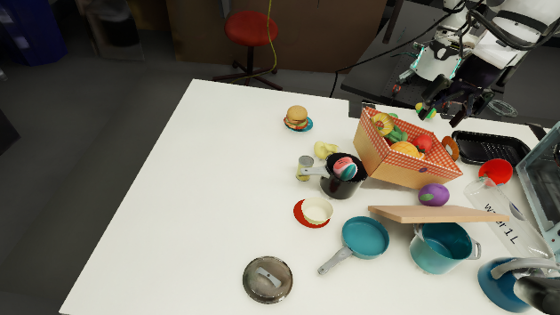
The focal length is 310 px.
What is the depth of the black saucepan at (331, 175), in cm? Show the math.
Actual span ≈ 12.6 cm
Edges: (321, 188), (350, 154)
Span in the image = √((350 − 321)² + (188 − 154)²) = 45 px
Depth = focal length × actual span ÷ span in the image = 310 × 12.6 ÷ 45 = 86.8 cm
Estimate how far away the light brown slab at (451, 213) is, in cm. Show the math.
Actual span ≈ 26.3 cm
Edges: (379, 214), (495, 213)
Span in the image = √((495 − 379)² + (214 − 213)²) = 116 px
Depth = focal length × actual span ÷ span in the image = 310 × 26.3 ÷ 116 = 70.3 cm
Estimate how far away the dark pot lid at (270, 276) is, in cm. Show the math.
Actual span ≈ 11.3 cm
Edges: (250, 297), (285, 262)
Span in the image = √((285 − 250)² + (297 − 262)²) = 49 px
Depth = focal length × actual span ÷ span in the image = 310 × 11.3 ÷ 49 = 71.5 cm
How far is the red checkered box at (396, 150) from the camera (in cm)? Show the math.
Actual span ≈ 29.8 cm
Edges: (354, 136), (463, 174)
Span in the image = √((463 − 354)² + (174 − 136)²) = 115 px
Depth = focal length × actual span ÷ span in the image = 310 × 29.8 ÷ 115 = 80.3 cm
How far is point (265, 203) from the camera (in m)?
0.827
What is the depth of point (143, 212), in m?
0.785
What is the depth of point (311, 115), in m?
1.089
